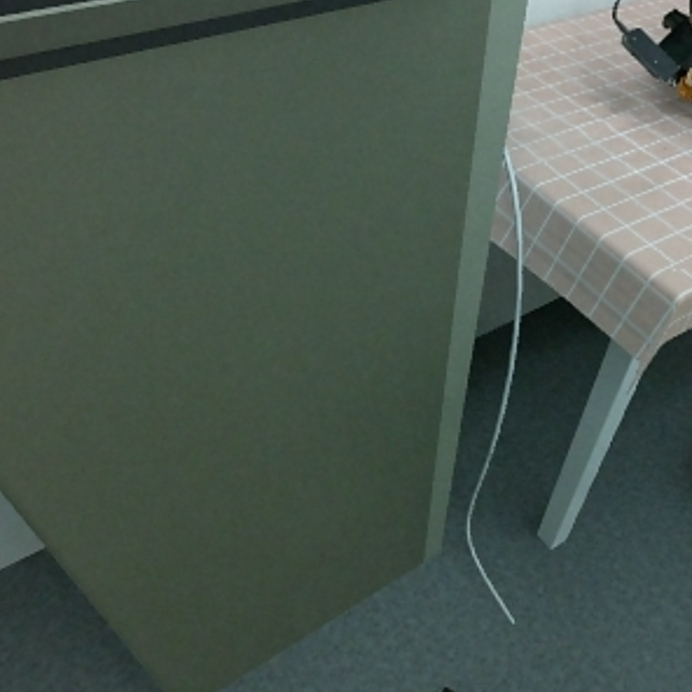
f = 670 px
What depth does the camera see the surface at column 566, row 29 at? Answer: about 114.7cm
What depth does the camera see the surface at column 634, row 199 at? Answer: about 80.8cm
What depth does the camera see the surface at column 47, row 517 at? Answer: about 66.3cm
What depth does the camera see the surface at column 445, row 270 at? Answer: about 73.6cm
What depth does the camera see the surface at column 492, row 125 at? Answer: about 63.4cm
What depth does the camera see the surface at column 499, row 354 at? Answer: about 165.1cm
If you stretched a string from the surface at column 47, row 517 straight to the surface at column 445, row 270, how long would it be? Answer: about 46.2cm
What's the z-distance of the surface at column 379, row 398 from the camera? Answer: about 83.0cm
